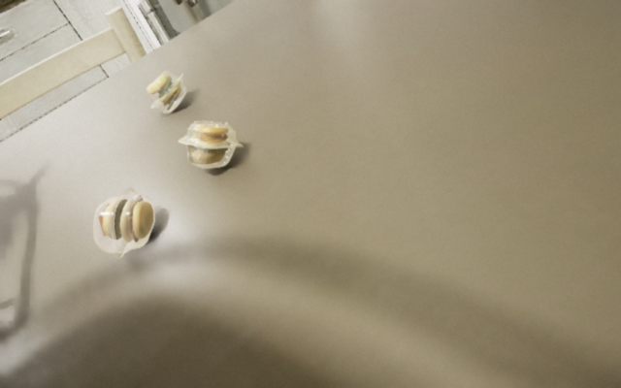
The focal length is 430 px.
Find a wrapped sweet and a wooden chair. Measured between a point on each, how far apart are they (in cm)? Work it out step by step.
Wrapped sweet: pixel (165, 95), depth ≈ 41.1 cm
Wooden chair: pixel (102, 51), depth ≈ 72.7 cm
Gap in the image plane ≈ 25.7 cm
Depth gap = 72.7 − 41.1 = 31.6 cm
Straight-line distance = √(gap in the image plane² + depth gap²) = √(25.7² + 31.6²) = 40.7 cm
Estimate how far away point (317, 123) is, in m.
0.324
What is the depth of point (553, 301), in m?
0.170
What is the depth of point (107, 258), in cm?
29.1
